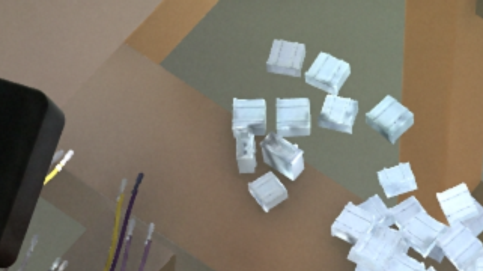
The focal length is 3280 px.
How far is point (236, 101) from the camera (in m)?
0.959
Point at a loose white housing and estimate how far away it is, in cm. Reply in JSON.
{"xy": [246, 166], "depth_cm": 94.9}
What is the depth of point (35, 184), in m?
0.786
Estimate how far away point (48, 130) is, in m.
0.784
